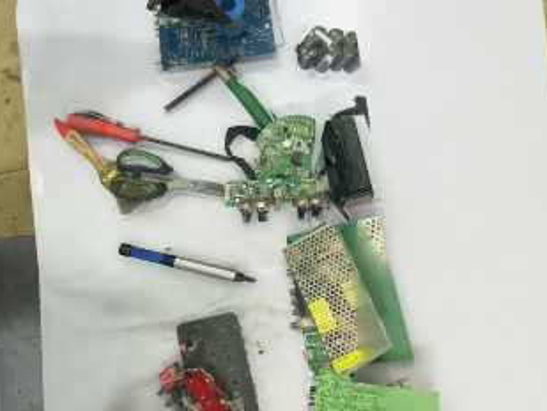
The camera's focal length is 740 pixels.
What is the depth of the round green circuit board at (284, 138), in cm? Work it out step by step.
Physical size ≈ 8.1 cm
Endpoints: (284, 116), (284, 176)
Size in the image = 176 − 116 = 60 px
Distance = focal length × physical size ÷ size in the image = 740 × 8.1 ÷ 60 = 99.9 cm
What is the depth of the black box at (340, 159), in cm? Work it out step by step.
Physical size ≈ 12.2 cm
Endpoints: (331, 120), (352, 205)
Size in the image = √((352 − 331)² + (205 − 120)²) = 88 px
Distance = focal length × physical size ÷ size in the image = 740 × 12.2 ÷ 88 = 102.6 cm
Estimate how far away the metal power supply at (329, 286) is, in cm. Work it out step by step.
Physical size ≈ 18.2 cm
Endpoints: (305, 233), (366, 364)
Size in the image = √((366 − 305)² + (364 − 233)²) = 145 px
Distance = focal length × physical size ÷ size in the image = 740 × 18.2 ÷ 145 = 92.9 cm
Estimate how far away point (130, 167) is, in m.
1.01
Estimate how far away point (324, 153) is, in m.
1.02
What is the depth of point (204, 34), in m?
1.03
